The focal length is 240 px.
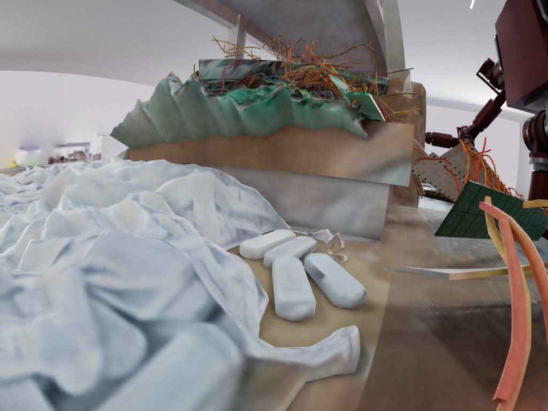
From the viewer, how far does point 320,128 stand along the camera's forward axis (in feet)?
0.758

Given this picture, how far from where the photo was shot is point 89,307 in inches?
2.22

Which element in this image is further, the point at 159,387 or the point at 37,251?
the point at 37,251

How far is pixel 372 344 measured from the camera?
3.32 inches

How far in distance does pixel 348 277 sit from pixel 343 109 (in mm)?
154

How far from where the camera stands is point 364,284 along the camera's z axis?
137 millimetres

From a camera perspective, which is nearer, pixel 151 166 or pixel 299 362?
pixel 299 362

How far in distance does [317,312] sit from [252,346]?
0.049 metres

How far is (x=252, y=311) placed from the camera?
0.324ft

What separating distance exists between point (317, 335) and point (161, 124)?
0.348 meters

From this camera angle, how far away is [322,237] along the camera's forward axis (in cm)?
21.5

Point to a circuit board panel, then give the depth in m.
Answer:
(447, 183), 0.286 m

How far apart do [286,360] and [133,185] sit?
206mm

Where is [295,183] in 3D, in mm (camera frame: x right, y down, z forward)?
(23, -23, 258)

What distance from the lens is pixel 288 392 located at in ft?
0.193

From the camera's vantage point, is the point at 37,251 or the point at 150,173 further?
the point at 150,173

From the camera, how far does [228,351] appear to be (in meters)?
0.061

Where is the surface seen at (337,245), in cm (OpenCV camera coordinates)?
(5.4, 3.4, 19.4)

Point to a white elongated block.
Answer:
(292, 284)
